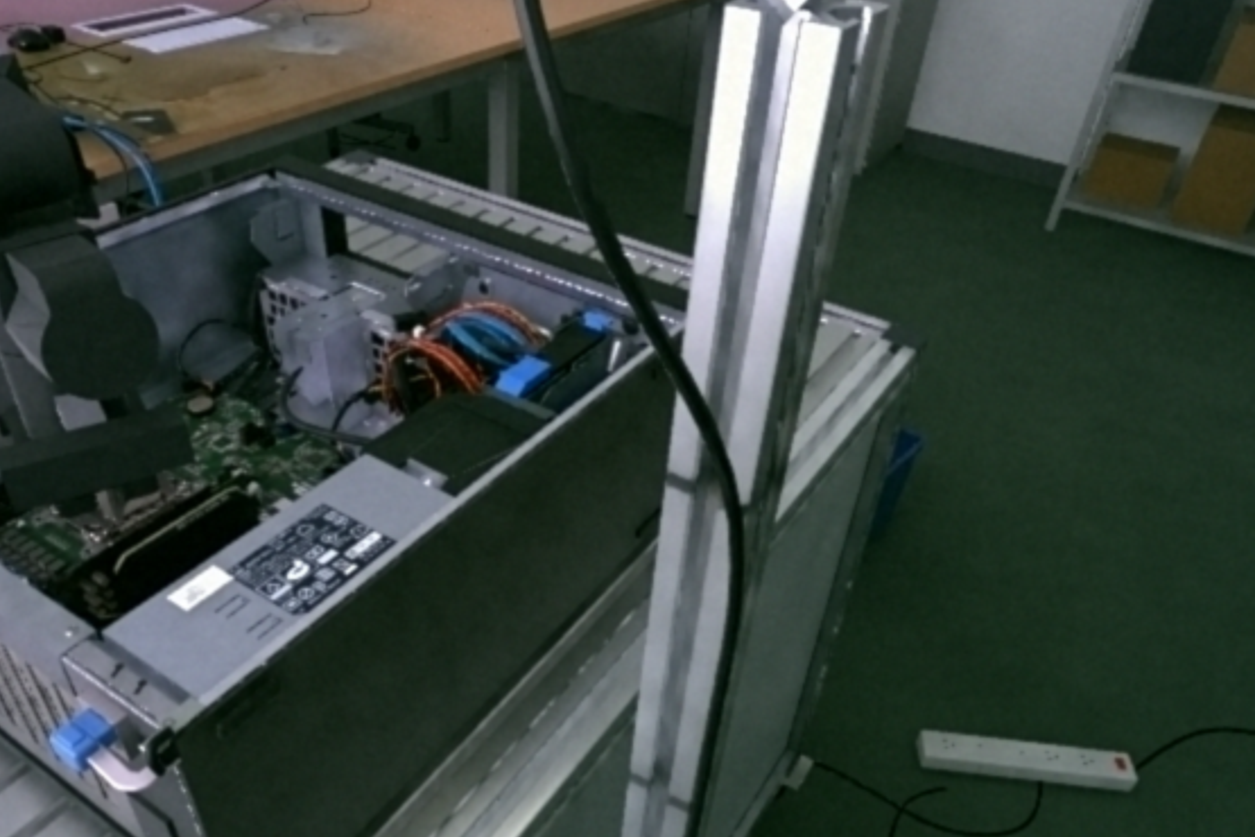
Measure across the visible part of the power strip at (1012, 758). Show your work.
Real size ≈ 34.7 cm
Endpoints: (918, 748), (1135, 773)
Size in pixels = √((1135 - 918)² + (773 - 748)²) = 218 px
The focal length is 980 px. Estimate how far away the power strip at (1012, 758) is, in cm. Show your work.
Depth = focal length · real size / size in pixels = 980 · 34.7 / 218 = 156.0 cm
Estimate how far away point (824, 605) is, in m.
1.224
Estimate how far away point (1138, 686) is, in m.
1.777
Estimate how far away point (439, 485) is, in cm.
51.9
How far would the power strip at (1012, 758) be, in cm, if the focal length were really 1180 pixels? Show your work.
Depth = focal length · real size / size in pixels = 1180 · 34.7 / 218 = 187.8 cm
